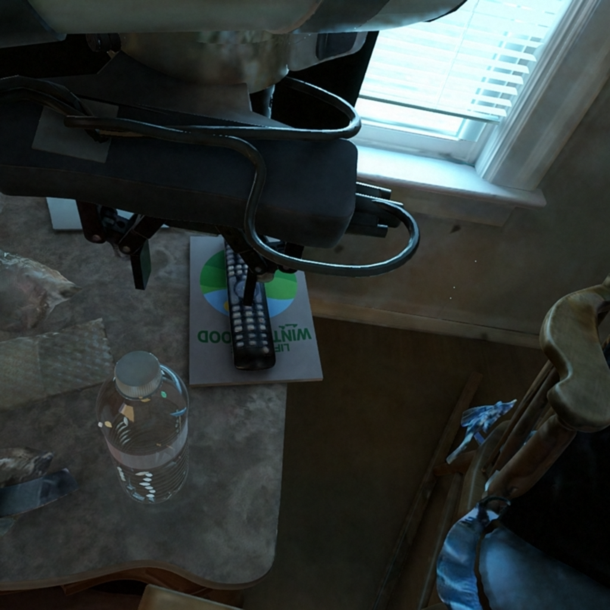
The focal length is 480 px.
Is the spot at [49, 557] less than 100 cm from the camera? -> yes
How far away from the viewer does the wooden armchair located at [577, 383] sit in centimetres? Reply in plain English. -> The wooden armchair located at [577, 383] sits about 47.0 cm away.
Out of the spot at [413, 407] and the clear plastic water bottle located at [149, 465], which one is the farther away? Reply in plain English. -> The spot at [413, 407] is more distant.
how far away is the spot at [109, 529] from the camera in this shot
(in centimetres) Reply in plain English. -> Depth: 43.4 cm.
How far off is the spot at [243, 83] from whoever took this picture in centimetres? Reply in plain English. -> I'd estimate 20.8 cm.
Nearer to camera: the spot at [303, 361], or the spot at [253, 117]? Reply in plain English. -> The spot at [253, 117], I think.
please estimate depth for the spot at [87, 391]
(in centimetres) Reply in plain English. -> It's roughly 50.9 cm from the lens.
